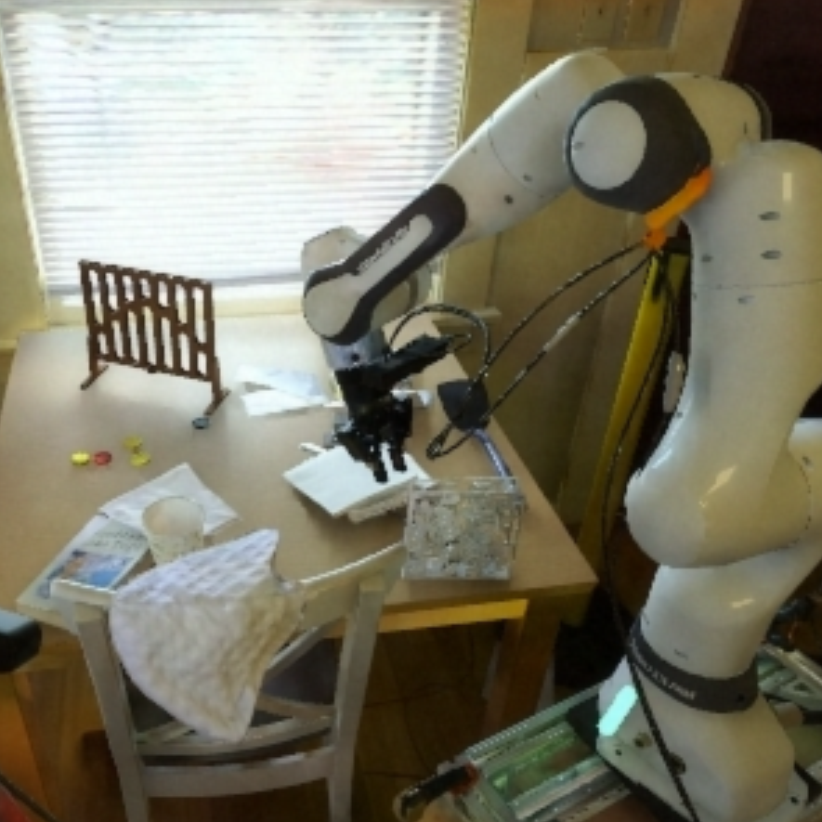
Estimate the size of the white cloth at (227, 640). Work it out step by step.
Real size ≈ 21.6 cm
Edges: (134, 685), (305, 603)
Apparent size = √((305 - 134)² + (685 - 603)²) = 190 px
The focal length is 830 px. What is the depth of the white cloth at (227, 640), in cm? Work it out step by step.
Depth = focal length × real size / apparent size = 830 × 21.6 / 190 = 94.4 cm
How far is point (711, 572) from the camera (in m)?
0.809
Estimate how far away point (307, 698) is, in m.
1.322
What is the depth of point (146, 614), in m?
0.926
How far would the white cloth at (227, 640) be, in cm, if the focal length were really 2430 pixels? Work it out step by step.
Depth = focal length × real size / apparent size = 2430 × 21.6 / 190 = 276.3 cm
